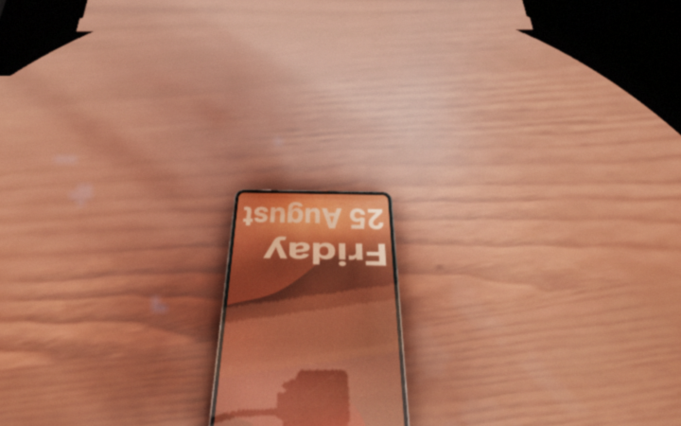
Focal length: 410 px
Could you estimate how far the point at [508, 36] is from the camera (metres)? 0.273 m
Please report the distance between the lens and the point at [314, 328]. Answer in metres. 0.172 m
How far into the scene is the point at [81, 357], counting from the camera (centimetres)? 16.8 cm
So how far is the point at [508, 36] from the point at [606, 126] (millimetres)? 82 mm
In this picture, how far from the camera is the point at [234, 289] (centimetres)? 17.7 cm
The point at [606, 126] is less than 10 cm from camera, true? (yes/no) no
